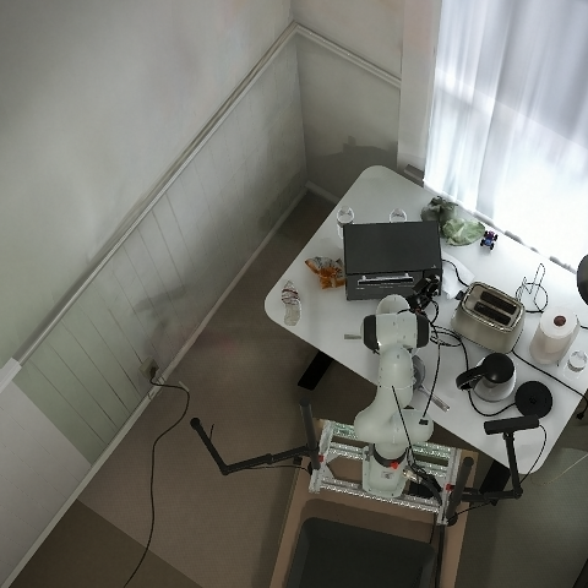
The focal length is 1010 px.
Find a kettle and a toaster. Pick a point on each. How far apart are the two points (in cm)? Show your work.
Kettle: pixel (499, 368), depth ≈ 352.8 cm
Toaster: pixel (495, 320), depth ≈ 372.5 cm
Gap across the image ≈ 16.2 cm
Depth gap = 372.5 − 352.8 = 19.7 cm
Straight-line distance = √(gap across the image² + depth gap²) = √(16.2² + 19.7²) = 25.5 cm
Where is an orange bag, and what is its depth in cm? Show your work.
Location: (326, 267)
Edges: (323, 257), (327, 287)
Size in the image = √((327 − 323)² + (287 − 257)²) = 30 px
Actual size ≈ 12.0 cm
Distance = focal length × actual size ÷ size in the image = 1010 × 12.0 ÷ 30 = 404.0 cm
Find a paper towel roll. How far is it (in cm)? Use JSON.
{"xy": [555, 346], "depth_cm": 356.7}
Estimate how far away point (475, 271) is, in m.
3.911
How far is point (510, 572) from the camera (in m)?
4.179
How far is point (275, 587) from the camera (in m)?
3.402
